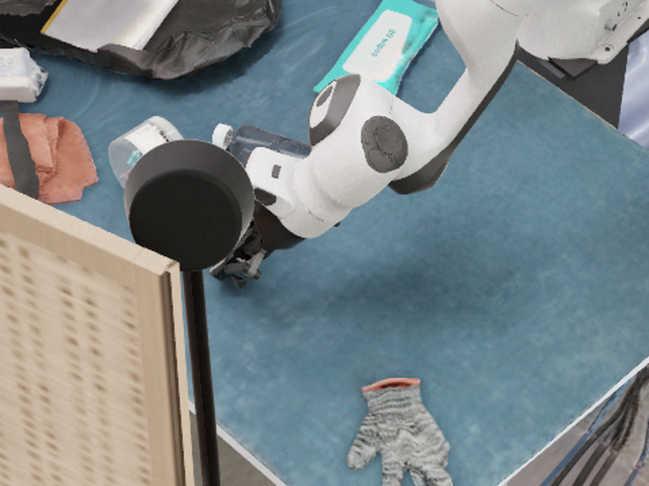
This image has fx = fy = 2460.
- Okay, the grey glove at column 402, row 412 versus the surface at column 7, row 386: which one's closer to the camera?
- The surface at column 7, row 386.
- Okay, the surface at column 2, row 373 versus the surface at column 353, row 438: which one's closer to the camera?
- The surface at column 2, row 373.
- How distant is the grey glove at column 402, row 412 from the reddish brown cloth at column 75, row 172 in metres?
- 0.59 metres.
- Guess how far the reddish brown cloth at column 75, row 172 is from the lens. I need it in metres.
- 3.28 metres.
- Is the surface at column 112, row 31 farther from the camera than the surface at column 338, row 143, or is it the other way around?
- The surface at column 112, row 31.
